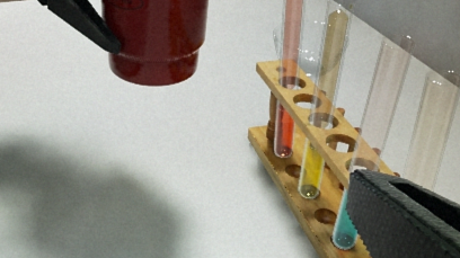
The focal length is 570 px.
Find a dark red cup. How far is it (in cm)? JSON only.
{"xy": [155, 24], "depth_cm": 37.8}
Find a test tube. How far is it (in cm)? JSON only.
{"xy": [427, 151], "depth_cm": 30.2}
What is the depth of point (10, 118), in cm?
57.7
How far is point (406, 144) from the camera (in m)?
0.56
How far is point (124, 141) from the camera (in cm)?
54.9
